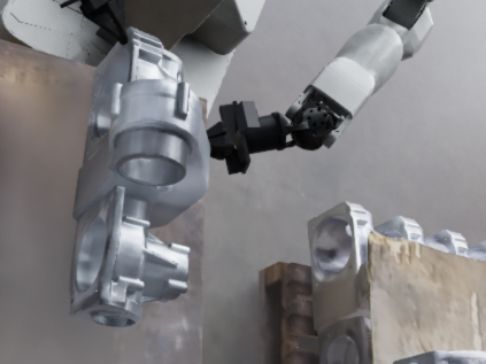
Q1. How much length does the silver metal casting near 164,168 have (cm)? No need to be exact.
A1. 47

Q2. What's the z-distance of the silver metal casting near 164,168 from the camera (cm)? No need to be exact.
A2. 114

